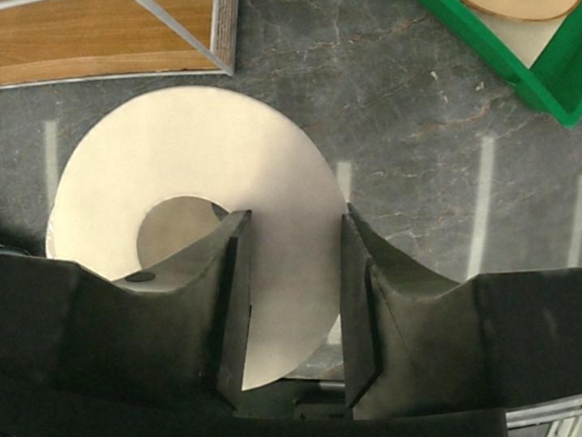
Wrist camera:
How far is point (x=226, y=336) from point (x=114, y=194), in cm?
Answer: 6.8 cm.
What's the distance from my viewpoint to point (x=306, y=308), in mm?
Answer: 137 mm.
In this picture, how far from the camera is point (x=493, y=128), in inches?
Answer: 14.4 in.
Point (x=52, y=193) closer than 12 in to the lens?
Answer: Nope.
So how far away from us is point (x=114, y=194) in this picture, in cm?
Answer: 13.2 cm.
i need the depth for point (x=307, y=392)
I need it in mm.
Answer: 436 mm.
